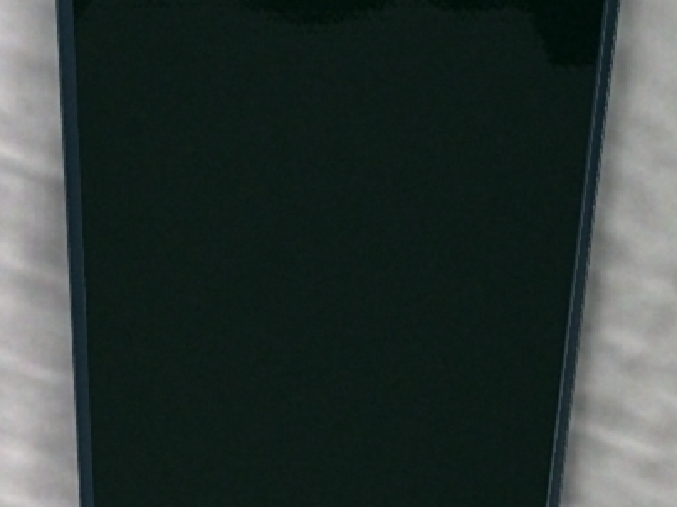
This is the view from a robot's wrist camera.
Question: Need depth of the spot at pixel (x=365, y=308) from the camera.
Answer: roughly 21.7 cm

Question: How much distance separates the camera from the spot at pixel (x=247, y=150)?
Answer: roughly 20.7 cm

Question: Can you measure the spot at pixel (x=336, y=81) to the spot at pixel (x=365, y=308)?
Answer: roughly 3.4 cm

